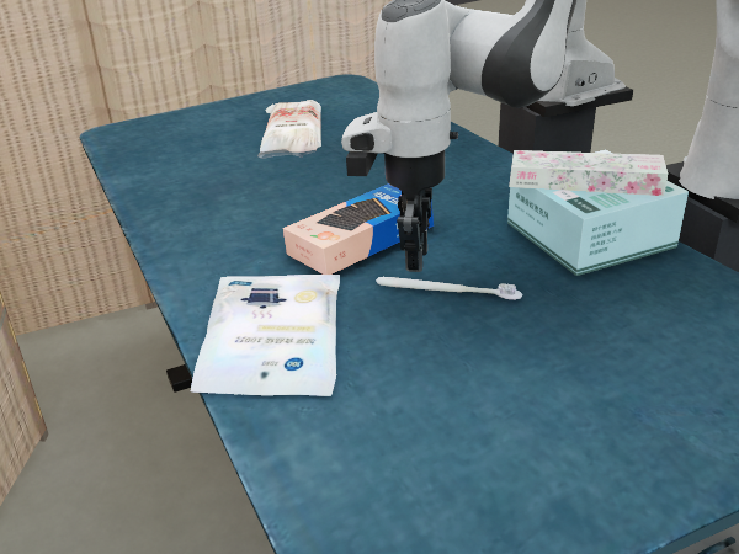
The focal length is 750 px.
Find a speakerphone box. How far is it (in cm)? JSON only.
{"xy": [632, 232], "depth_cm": 101.6}
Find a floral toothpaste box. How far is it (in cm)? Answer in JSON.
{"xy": [636, 175], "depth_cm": 100.8}
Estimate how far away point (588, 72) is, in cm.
153.5
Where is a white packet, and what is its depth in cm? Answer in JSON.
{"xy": [291, 334], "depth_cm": 95.1}
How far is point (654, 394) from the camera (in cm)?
81.5
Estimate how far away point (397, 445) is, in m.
0.788
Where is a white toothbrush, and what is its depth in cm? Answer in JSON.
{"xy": [514, 294], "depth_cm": 99.1}
